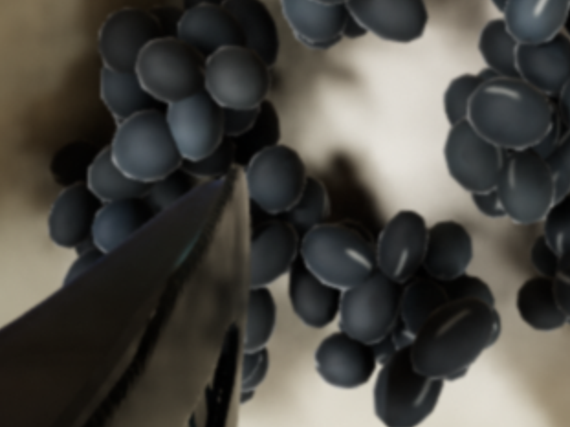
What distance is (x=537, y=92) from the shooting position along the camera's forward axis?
0.10 meters

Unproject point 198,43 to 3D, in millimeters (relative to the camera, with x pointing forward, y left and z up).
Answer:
(110, 11, 22)

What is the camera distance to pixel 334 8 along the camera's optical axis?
0.10 m

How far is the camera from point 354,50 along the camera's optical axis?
12.3cm

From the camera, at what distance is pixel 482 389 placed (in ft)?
0.47

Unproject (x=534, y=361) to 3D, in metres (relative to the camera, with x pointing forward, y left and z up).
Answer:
(0.139, -0.041, -0.024)

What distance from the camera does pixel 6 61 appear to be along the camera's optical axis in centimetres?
11.8

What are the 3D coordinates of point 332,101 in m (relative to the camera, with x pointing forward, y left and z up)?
(0.127, -0.007, 0.017)

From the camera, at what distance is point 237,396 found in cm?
8.6

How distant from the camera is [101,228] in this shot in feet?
0.39

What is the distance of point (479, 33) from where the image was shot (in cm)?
11.8

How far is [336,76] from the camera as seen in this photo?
12.5 cm
